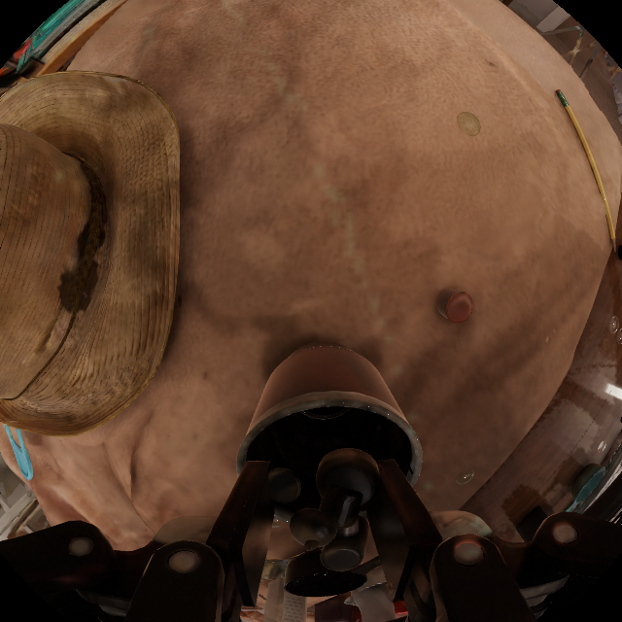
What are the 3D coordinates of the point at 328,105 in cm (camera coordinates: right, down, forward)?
(1.1, -13.5, 14.2)

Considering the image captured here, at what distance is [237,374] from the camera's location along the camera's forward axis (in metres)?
0.175

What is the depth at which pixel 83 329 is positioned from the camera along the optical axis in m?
0.144

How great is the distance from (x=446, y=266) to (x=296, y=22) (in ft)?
0.731

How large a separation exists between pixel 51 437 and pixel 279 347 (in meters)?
0.340

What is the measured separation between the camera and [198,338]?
0.172 metres

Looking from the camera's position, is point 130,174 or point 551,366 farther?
point 551,366

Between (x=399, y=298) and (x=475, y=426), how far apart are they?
132 millimetres

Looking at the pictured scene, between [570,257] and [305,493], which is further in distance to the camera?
[570,257]

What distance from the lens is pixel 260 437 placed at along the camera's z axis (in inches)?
4.81

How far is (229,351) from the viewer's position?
17.2 cm

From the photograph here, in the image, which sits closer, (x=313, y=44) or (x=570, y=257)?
(x=313, y=44)

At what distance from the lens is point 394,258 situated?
161mm

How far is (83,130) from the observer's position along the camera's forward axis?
0.128 metres

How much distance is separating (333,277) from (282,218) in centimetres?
4.8

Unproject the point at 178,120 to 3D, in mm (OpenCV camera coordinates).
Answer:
(-95, -136, 145)

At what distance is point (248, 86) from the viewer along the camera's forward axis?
0.460ft
